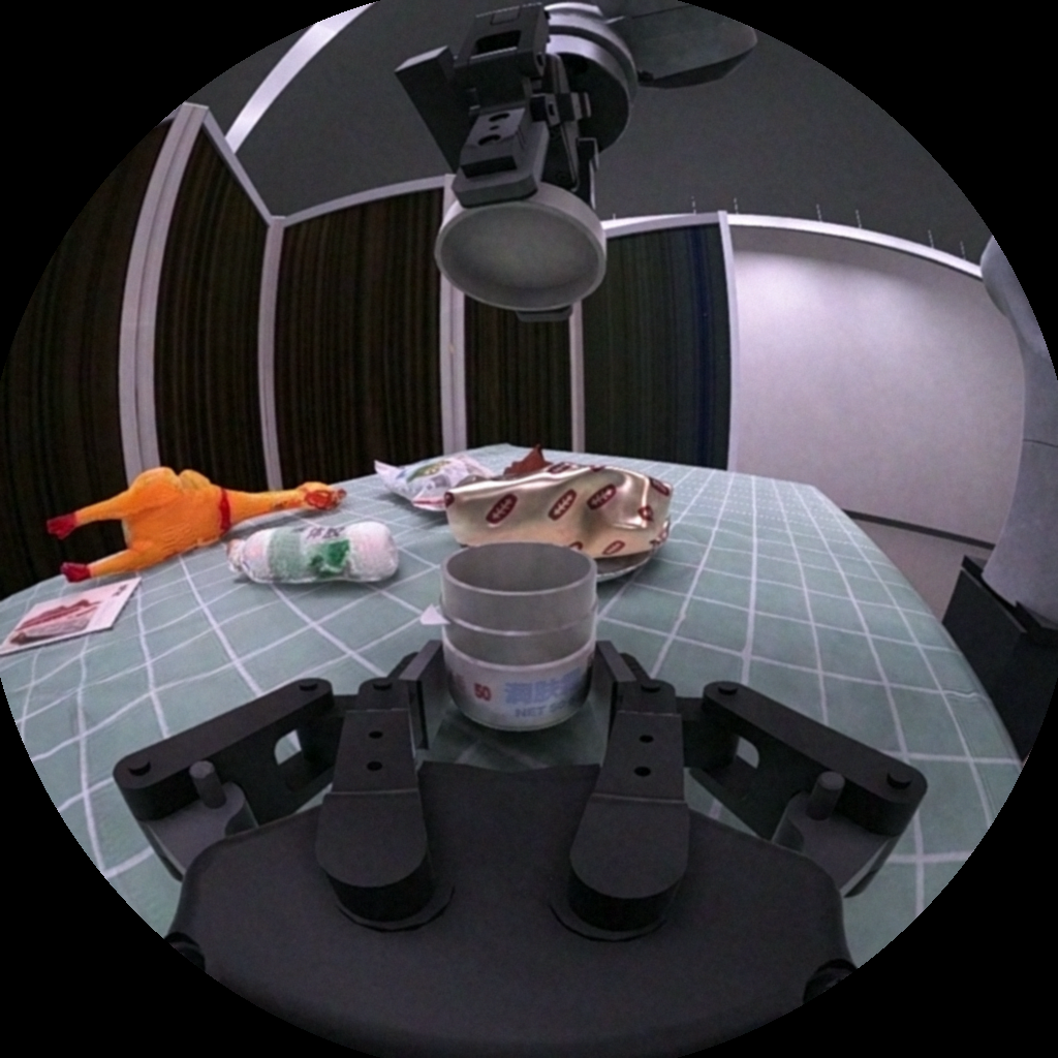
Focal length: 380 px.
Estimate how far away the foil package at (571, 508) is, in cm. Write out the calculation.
Actual span ≈ 14.7 cm
Endpoints: (444, 496), (670, 518)
Span in pixels = √((670 − 444)² + (518 − 496)²) = 227 px
Depth = focal length × actual span / span in pixels = 380 × 14.7 / 227 = 24.6 cm
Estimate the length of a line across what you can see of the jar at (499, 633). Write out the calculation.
Actual span ≈ 4.4 cm
Endpoints: (442, 630), (595, 640)
Span in pixels = √((595 − 442)² + (640 − 630)²) = 153 px
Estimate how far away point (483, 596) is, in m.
0.090
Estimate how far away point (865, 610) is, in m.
0.172
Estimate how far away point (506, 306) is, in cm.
12.2
